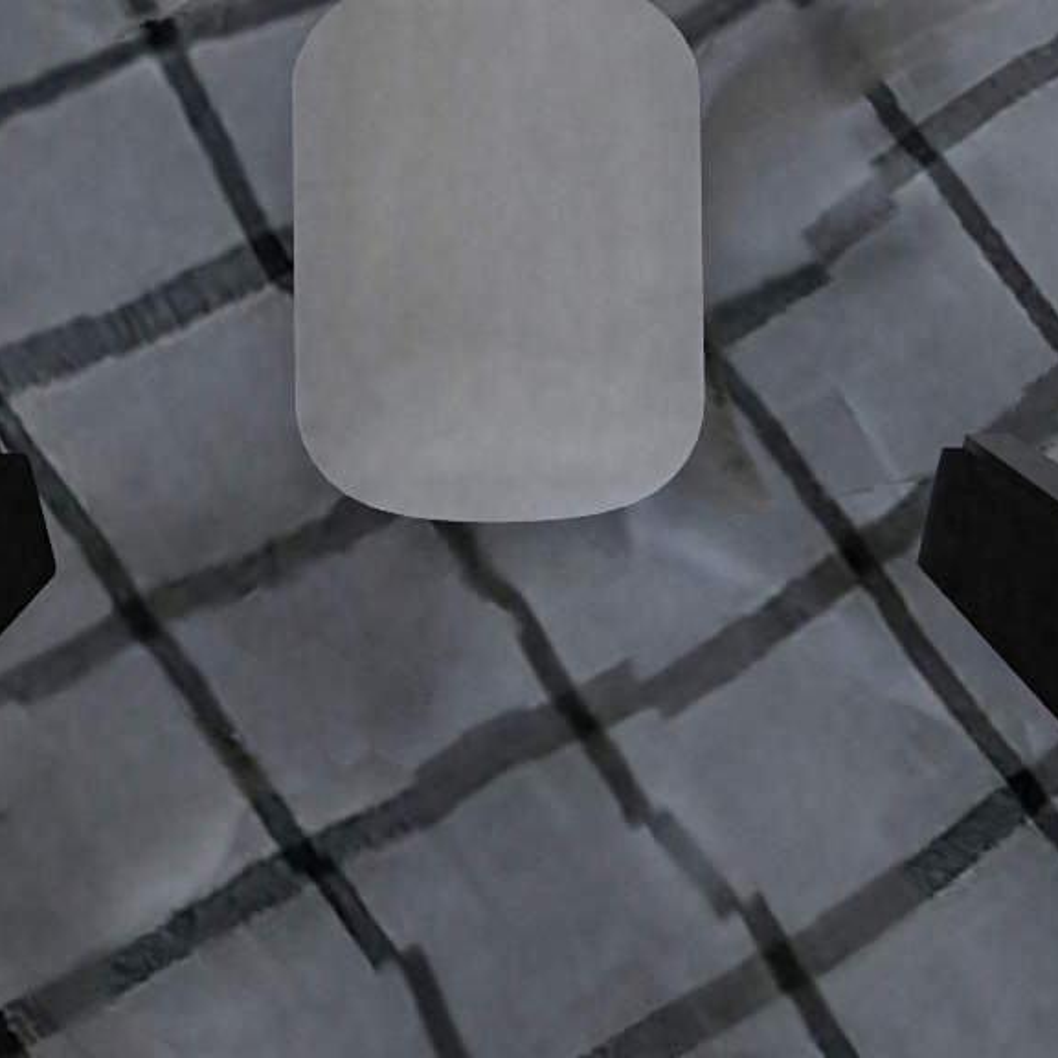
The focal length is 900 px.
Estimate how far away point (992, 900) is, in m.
0.166
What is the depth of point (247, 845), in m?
0.163
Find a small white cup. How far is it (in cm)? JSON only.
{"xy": [471, 182], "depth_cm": 11.5}
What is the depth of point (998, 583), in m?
0.073
